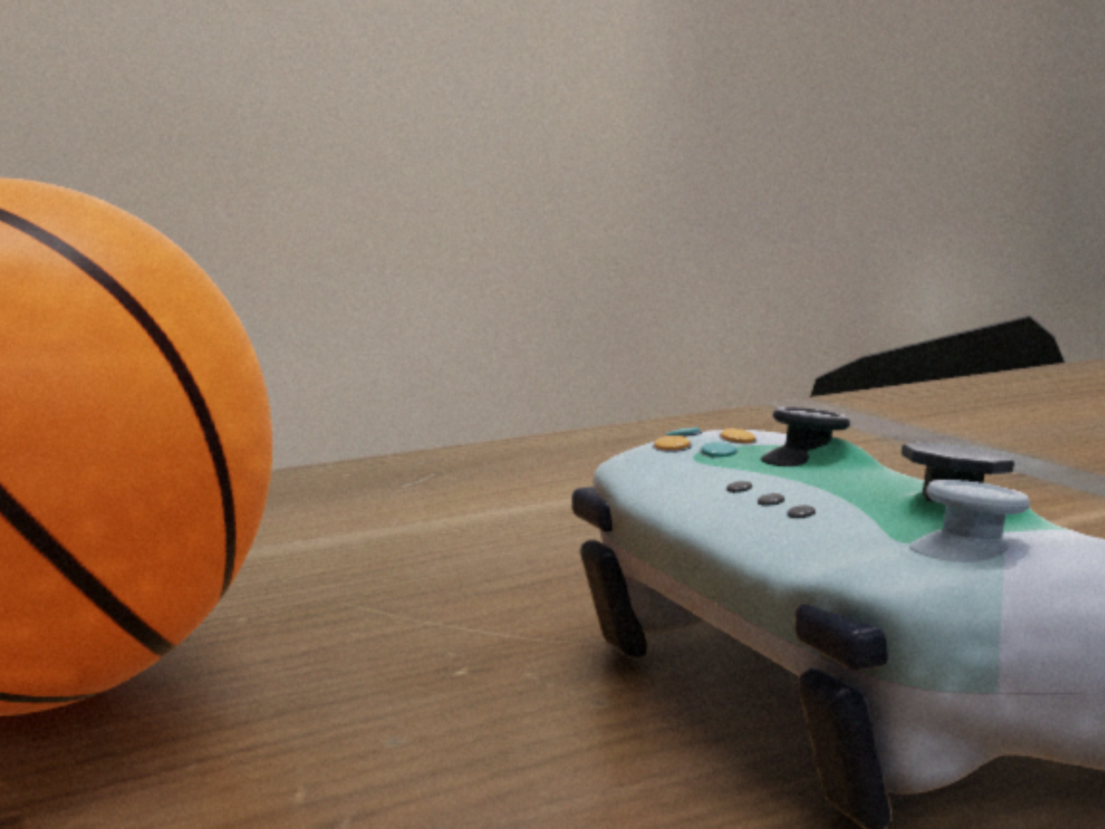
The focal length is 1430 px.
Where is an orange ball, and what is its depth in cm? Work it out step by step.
Position in the image: (45, 540)
Endpoints: (43, 182), (43, 709)
Size in pixels = 709 - 182 = 527 px
Real size ≈ 10.7 cm
Distance from the camera = focal length · real size / size in pixels = 1430 · 10.7 / 527 = 29.0 cm
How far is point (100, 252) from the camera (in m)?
0.285
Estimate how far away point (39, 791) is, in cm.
27.7
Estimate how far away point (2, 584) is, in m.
0.266
